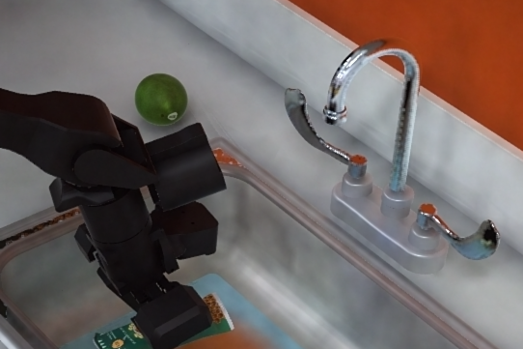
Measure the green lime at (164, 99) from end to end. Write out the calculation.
Actual size ≈ 5.9 cm
Edges: (135, 99), (188, 99)
Size in the image = 188 - 135 = 53 px
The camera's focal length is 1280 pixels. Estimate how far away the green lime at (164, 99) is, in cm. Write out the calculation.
Distance = focal length × actual size / size in the image = 1280 × 5.9 / 53 = 142.5 cm
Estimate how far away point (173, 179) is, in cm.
112.2
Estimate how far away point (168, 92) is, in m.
1.410
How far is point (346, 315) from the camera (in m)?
1.345
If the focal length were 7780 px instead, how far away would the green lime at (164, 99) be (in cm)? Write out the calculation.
Distance = focal length × actual size / size in the image = 7780 × 5.9 / 53 = 866.1 cm
